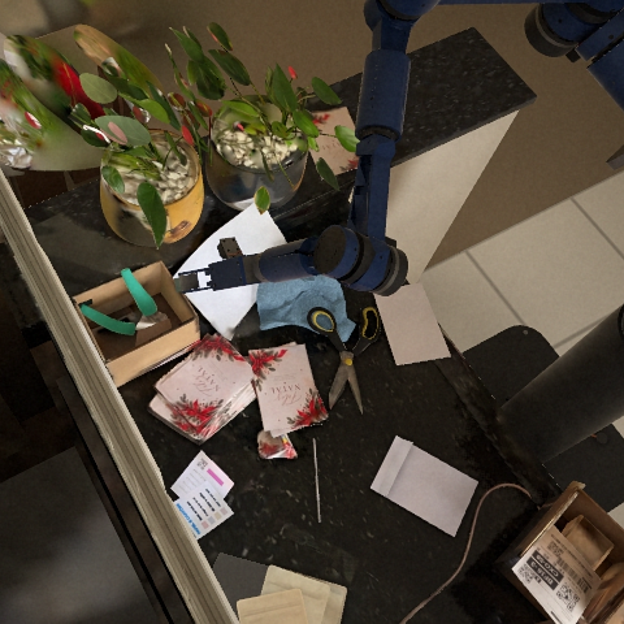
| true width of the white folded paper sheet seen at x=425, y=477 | 0.10 m |
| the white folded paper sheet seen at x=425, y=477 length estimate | 0.15 m |
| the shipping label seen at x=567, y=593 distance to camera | 1.04 m |
